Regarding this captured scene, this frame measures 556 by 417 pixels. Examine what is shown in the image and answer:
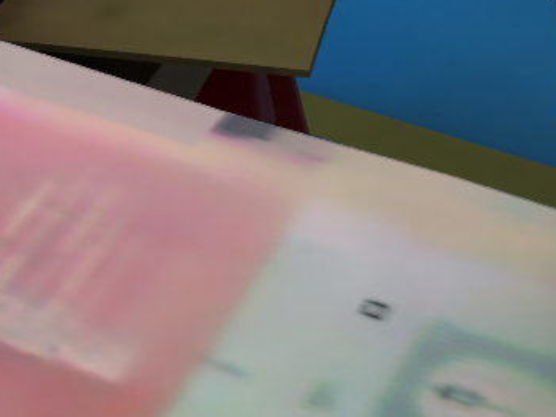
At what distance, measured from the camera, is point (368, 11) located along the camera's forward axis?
1.86 metres

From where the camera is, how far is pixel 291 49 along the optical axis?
69.7 cm

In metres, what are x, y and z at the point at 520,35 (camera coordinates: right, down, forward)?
(0.234, -0.167, 1.829)

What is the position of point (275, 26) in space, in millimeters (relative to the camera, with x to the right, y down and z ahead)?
(-1, -68, 708)

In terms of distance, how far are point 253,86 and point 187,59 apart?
35.3 centimetres

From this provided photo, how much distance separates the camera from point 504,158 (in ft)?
5.58

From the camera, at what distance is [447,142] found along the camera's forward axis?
171.8 centimetres

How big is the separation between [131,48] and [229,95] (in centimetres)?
31.7

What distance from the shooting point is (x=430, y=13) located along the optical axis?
1859mm

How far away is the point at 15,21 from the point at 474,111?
1.06 m

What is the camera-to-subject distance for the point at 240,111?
1.04 m

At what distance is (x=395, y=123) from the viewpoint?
1739mm

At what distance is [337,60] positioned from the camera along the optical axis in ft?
5.94

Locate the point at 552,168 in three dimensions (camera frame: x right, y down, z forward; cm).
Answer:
(24.4, -3.6, 168.8)

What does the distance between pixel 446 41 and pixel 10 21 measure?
113.4 cm

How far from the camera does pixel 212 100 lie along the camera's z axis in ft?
3.29
